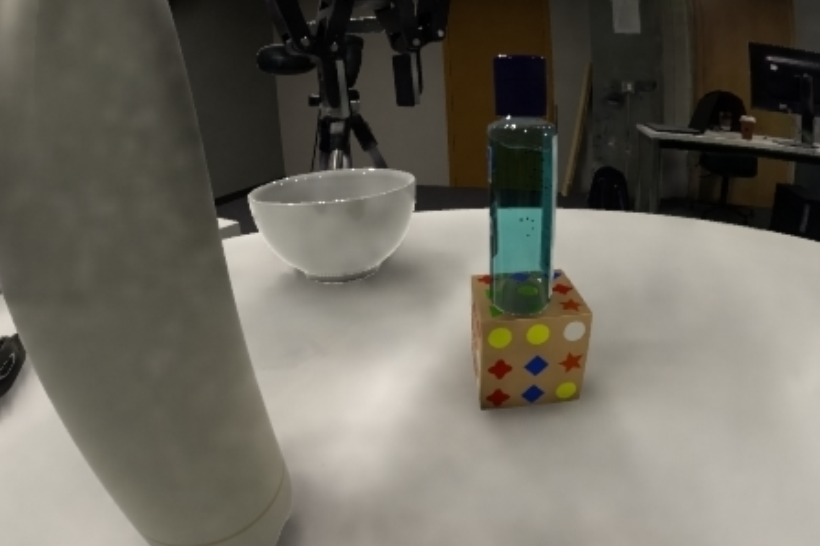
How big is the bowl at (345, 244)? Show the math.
Real span ≈ 12.7 cm
Edge pixels: (257, 226), (408, 226)
Apparent span = 408 - 257 = 151 px
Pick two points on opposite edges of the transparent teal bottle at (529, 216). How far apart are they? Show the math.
Real span ≈ 2.8 cm
Edge pixels: (489, 216), (555, 216)
Apparent span = 555 - 489 = 66 px
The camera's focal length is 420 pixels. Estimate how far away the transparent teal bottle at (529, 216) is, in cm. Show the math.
Depth = focal length * real span / apparent span = 420 * 2.8 / 66 = 17.8 cm
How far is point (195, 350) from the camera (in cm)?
9.1
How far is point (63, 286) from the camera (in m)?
0.066
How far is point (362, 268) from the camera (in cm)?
35.3
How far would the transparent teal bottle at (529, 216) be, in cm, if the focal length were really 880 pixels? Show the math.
Depth = focal length * real span / apparent span = 880 * 2.8 / 66 = 37.3 cm
